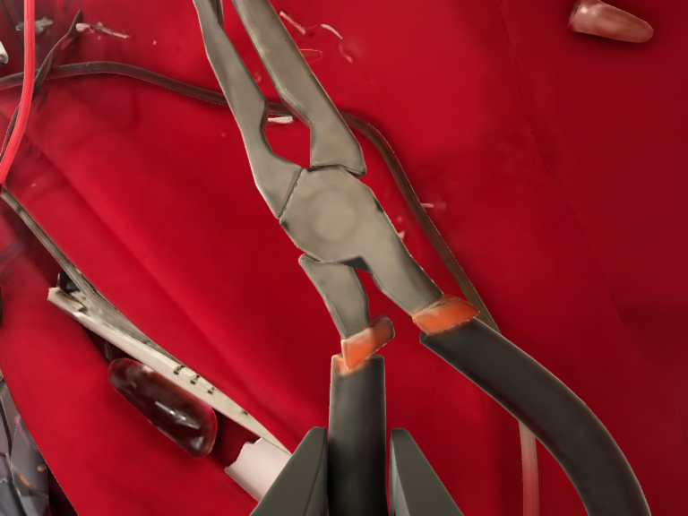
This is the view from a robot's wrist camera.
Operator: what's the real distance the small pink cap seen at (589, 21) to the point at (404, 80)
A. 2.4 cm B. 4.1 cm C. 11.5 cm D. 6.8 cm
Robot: D
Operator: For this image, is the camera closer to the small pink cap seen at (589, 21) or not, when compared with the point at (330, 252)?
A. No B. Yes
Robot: A
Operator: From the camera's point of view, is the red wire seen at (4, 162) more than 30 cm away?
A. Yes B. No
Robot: B
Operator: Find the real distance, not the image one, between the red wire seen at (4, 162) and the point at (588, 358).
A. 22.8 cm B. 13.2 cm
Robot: A
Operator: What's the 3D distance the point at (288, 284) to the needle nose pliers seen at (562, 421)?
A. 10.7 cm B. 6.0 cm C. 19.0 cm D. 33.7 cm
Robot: A
